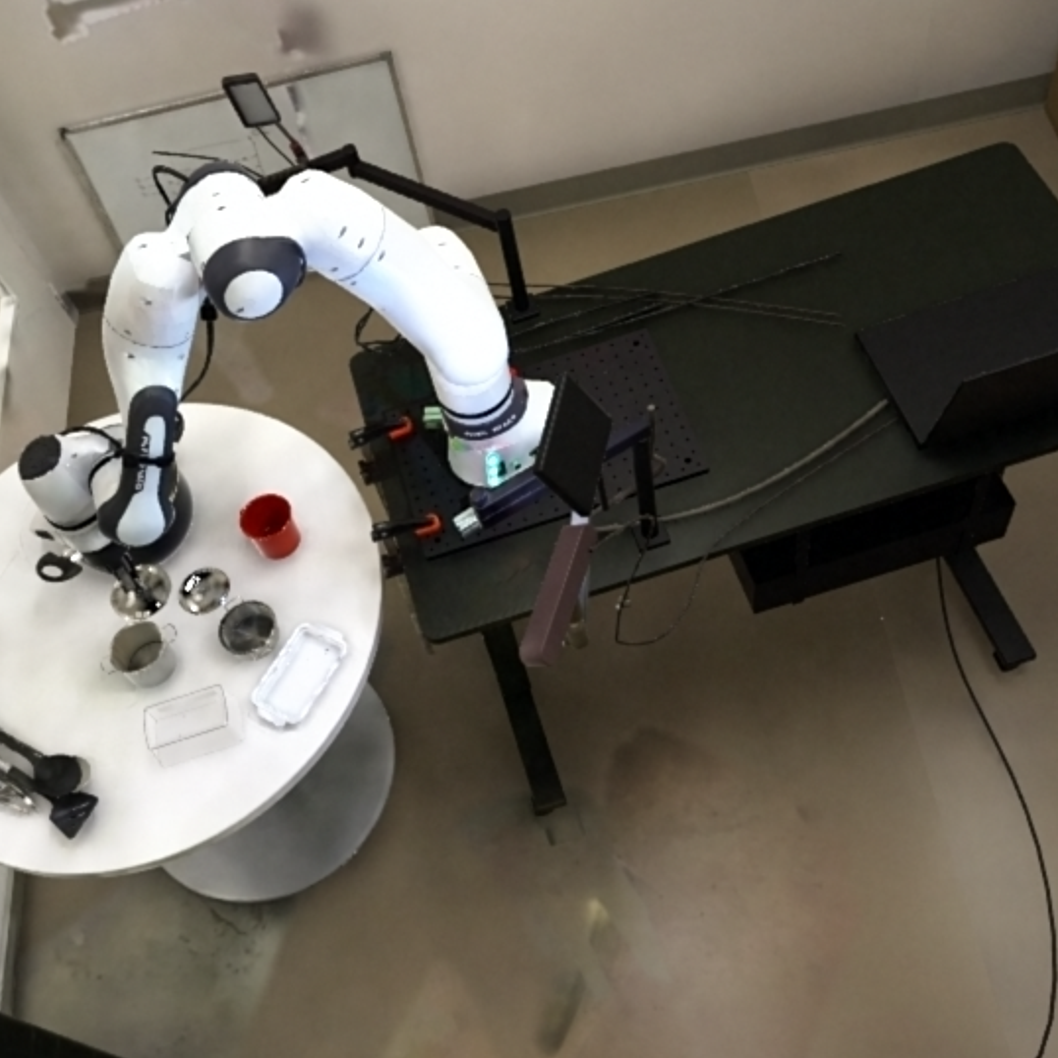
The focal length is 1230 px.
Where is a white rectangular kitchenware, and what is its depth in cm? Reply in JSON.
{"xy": [292, 675], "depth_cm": 199.7}
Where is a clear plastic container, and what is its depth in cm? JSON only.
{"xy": [174, 738], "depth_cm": 191.5}
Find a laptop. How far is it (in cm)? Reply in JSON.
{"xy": [1021, 351], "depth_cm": 186.3}
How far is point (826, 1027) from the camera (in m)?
2.25
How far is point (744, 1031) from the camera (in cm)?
227.8
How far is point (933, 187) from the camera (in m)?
2.08
